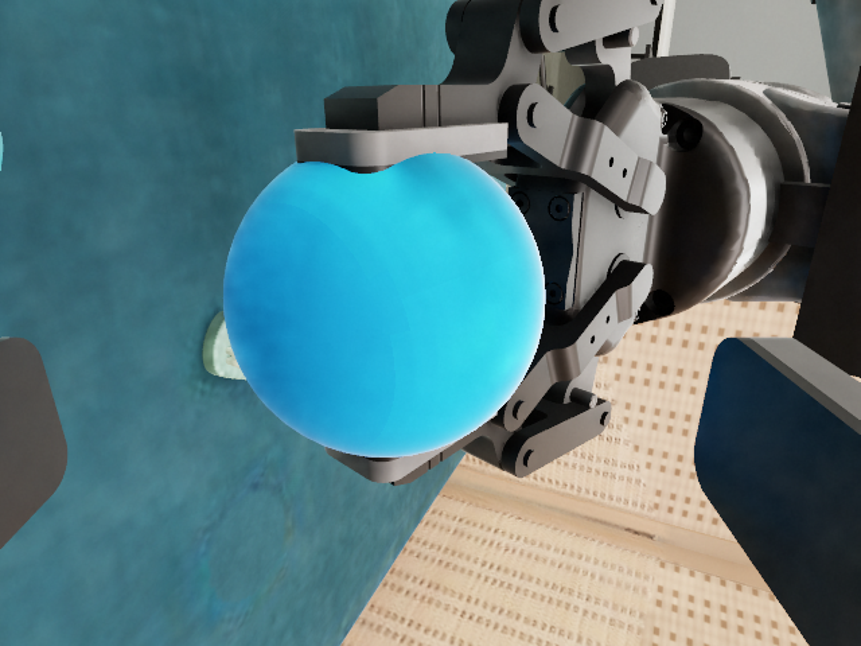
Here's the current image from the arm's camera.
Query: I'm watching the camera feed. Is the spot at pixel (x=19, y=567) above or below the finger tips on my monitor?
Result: Below
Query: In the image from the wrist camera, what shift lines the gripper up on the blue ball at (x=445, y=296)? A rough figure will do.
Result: Right 1 centimetre and up 1 centimetre
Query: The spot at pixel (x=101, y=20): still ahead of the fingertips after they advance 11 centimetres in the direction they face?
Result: Yes
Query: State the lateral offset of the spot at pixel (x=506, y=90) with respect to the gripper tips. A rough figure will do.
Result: Right 2 centimetres
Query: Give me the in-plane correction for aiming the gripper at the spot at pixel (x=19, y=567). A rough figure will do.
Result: Left 15 centimetres and down 13 centimetres
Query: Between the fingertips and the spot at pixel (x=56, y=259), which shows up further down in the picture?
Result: The fingertips
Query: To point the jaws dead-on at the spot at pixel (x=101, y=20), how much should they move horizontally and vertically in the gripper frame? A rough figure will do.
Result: Left 12 centimetres and up 6 centimetres
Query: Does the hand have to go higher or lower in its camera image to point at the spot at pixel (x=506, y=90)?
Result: Up
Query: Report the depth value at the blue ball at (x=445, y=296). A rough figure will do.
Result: 8 centimetres
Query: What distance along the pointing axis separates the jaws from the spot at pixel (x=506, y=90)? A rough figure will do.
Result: 5 centimetres
